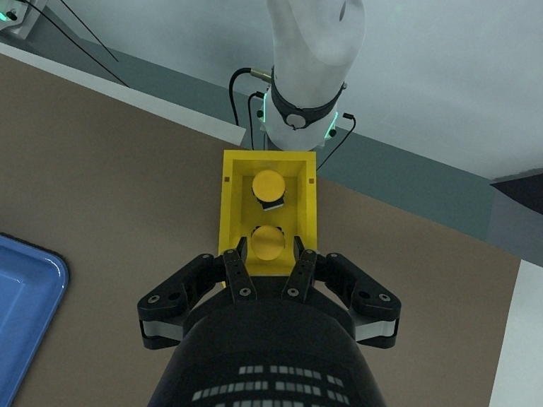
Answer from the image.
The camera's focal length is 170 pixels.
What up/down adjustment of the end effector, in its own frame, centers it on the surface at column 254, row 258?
0.05 meters down.
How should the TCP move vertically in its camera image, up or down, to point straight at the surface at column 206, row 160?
Up.
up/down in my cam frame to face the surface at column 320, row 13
Up.
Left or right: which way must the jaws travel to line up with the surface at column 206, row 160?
Left.
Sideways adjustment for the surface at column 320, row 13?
0.05 meters to the right.
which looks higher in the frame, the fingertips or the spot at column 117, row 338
The fingertips.
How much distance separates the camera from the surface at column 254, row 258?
0.26 meters.
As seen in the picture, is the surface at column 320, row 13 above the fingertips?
Yes.
